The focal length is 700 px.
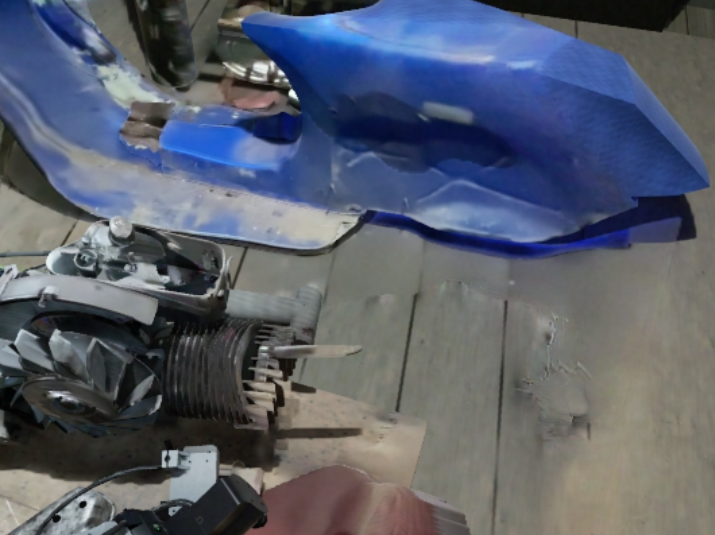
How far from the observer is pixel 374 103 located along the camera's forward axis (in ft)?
4.491

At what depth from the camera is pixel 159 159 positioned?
172.8cm

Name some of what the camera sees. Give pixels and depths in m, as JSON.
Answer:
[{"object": "grey scooter engine", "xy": [77, 357], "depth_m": 0.779}]

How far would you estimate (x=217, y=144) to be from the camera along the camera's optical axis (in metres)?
1.664

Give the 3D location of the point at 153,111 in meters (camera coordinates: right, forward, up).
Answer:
(-0.502, 1.737, 0.384)

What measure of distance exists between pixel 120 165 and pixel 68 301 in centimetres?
101.9

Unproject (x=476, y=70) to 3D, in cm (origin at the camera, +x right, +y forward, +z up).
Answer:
(22.4, 131.8, 37.0)

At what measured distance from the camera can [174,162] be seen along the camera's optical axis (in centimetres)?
165.2

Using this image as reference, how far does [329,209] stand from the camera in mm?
1643

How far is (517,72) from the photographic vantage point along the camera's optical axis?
4.382 ft

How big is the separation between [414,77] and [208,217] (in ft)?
1.955

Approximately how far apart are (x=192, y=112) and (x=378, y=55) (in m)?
0.729

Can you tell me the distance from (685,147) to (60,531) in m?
1.391

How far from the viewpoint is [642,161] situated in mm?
1469

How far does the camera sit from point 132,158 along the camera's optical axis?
1.701 m

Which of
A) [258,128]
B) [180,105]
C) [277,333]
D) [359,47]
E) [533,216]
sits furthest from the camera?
[180,105]

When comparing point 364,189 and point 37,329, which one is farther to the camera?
point 364,189

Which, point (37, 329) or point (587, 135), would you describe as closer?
point (37, 329)
